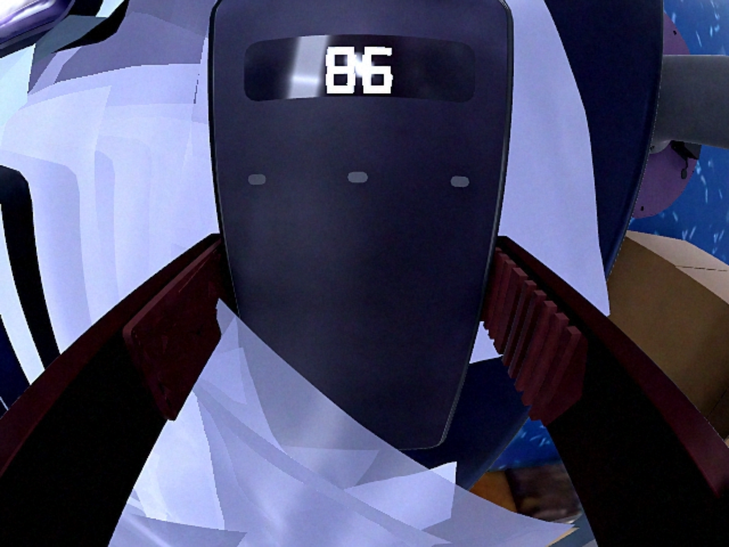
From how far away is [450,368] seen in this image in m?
0.083

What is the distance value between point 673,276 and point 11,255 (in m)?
1.049

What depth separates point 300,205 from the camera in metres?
0.064

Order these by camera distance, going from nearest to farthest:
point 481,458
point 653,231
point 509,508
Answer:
point 481,458
point 653,231
point 509,508

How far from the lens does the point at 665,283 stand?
59.1cm

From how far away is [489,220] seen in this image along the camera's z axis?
65 millimetres

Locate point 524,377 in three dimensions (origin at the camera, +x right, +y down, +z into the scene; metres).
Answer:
(0.031, 0.020, 0.053)

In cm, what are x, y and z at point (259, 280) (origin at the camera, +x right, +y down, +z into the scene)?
(-2.5, 0.2, 7.1)

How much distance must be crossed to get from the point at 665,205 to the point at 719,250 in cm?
114.9

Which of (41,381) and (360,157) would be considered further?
(360,157)

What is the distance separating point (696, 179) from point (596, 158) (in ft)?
4.832

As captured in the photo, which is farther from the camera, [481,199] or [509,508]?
[509,508]

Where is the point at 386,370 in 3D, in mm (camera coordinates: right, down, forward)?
(6, 27, 84)

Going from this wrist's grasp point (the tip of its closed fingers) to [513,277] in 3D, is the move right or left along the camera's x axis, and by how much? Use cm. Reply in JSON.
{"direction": "right", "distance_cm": 3.3}

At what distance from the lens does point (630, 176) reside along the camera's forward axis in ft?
0.337

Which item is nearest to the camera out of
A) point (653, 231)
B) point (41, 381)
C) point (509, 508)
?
point (41, 381)

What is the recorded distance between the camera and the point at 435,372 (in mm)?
84

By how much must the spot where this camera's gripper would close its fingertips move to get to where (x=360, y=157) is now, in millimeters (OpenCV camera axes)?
(1, -23, -22)

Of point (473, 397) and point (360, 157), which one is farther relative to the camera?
point (473, 397)

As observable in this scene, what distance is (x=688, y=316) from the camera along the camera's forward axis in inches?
19.55

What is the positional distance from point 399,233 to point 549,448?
6.467 feet

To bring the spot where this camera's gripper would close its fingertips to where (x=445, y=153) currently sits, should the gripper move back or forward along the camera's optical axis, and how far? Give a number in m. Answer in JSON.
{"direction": "back", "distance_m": 0.022}

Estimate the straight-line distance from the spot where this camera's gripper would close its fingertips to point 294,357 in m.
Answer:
0.028

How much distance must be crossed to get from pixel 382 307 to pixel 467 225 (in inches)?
1.08

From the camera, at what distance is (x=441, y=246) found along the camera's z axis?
68 millimetres

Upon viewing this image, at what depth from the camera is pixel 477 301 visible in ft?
0.242
